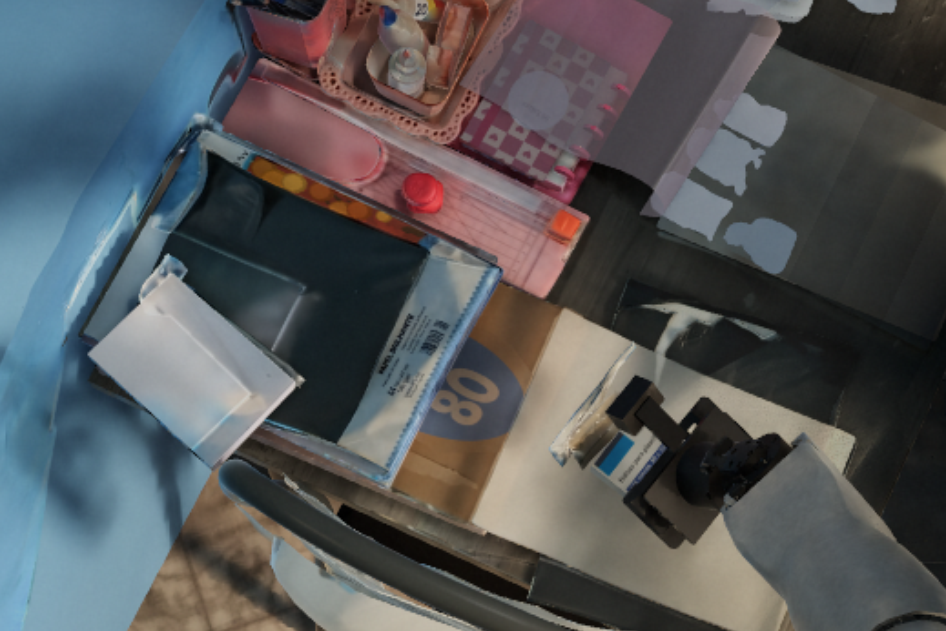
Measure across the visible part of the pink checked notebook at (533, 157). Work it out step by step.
Actual size ≈ 11.5 cm
Edge pixels: (470, 119), (572, 180)
Apparent size = √((572 − 470)² + (180 − 119)²) = 119 px
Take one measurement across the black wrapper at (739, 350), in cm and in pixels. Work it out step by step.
Actual size ≈ 23.1 cm
Edge pixels: (616, 310), (845, 386)
Apparent size = √((845 − 616)² + (386 − 310)²) = 241 px
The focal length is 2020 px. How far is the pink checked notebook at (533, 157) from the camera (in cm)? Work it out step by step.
Depth = focal length × actual size ÷ apparent size = 2020 × 11.5 ÷ 119 = 195.2 cm
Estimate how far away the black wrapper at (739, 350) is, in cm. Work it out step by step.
Depth = focal length × actual size ÷ apparent size = 2020 × 23.1 ÷ 241 = 193.6 cm
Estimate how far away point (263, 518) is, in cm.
264.6
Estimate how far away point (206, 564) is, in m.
2.631
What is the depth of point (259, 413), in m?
1.817
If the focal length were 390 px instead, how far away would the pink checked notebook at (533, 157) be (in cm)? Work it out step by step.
Depth = focal length × actual size ÷ apparent size = 390 × 11.5 ÷ 119 = 37.7 cm
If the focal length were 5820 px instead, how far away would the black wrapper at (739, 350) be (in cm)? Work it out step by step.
Depth = focal length × actual size ÷ apparent size = 5820 × 23.1 ÷ 241 = 557.9 cm
